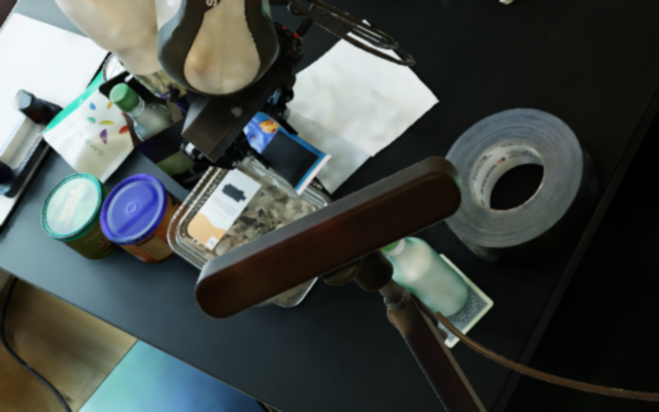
**Question:** The blue lid at (131, 222) vs point (67, 45): is the first one nearer the camera?
A. No
B. Yes
**Answer:** B

**Question:** camera-to-point (23, 110) minus camera-to-point (251, 390)?
A. 0.28m
B. 0.13m
C. 0.06m
**Answer:** A

**Question:** Can you estimate how far the teal-rimmed lid at (68, 210) is from the blue lid at (131, 222)?
A. 0.05m
B. 0.10m
**Answer:** B

**Question:** Please report the distance between the lens and the teal-rimmed lid at (68, 210).
A. 0.43m
B. 0.22m
C. 1.60m
D. 0.83m
**Answer:** C

